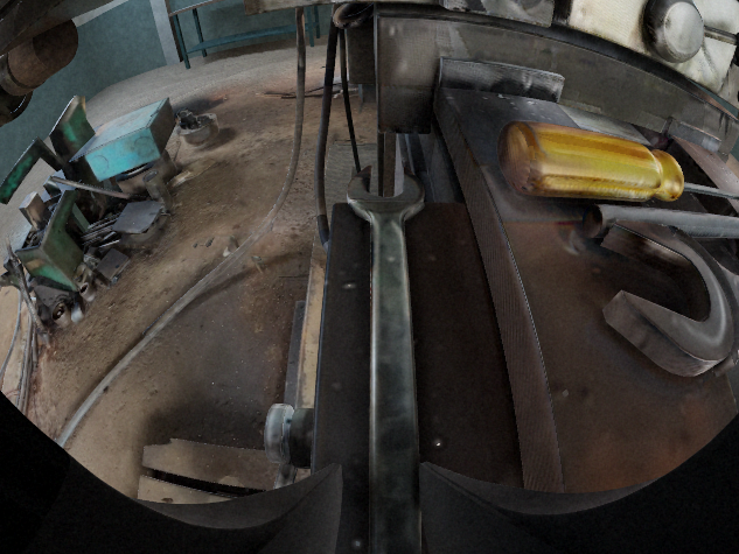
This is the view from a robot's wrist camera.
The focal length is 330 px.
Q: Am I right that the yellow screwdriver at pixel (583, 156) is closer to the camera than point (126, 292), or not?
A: Yep.
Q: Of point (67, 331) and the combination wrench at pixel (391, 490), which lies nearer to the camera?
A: combination wrench at pixel (391, 490)
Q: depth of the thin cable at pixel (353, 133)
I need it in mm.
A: 1063
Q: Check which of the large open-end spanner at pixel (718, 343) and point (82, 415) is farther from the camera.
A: point (82, 415)
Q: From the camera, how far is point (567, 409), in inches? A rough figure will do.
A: 3
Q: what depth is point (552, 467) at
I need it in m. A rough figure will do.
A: 0.07
